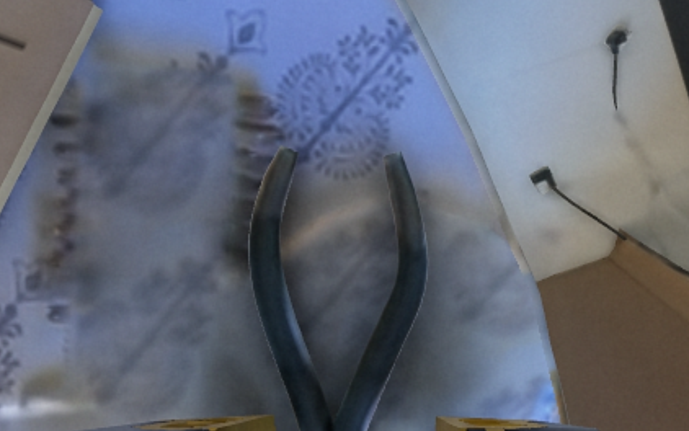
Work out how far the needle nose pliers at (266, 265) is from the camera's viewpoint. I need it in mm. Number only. 147
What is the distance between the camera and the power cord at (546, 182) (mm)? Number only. 796
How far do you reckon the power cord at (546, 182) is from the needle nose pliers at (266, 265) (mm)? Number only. 744
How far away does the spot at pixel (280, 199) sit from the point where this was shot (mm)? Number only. 146
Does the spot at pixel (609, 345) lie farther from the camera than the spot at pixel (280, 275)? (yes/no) Yes
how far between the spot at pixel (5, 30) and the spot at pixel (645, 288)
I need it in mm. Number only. 836
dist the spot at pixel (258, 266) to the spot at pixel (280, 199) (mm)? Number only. 20
